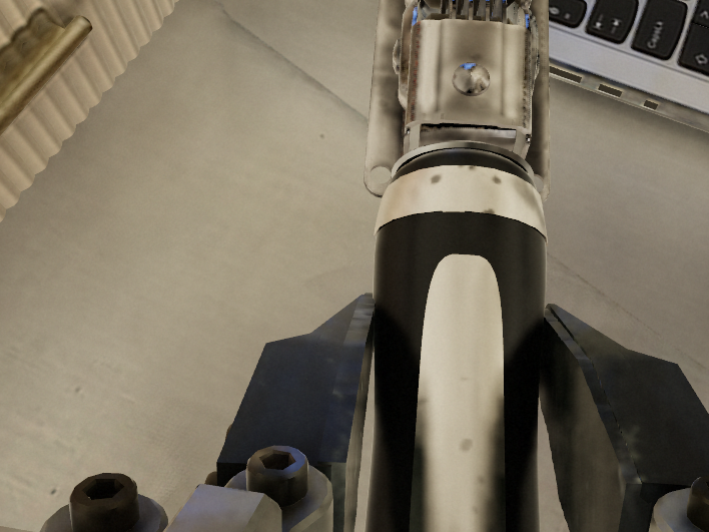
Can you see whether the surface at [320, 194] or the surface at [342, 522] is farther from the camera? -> the surface at [320, 194]
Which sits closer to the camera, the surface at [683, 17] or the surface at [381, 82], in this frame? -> the surface at [381, 82]
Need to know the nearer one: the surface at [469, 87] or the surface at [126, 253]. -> the surface at [469, 87]
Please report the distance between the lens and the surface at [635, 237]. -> 29.1 cm
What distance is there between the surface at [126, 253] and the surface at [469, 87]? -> 19.4 cm
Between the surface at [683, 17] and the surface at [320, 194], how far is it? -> 15.5 cm
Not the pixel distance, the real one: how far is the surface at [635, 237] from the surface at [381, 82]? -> 16.3 cm
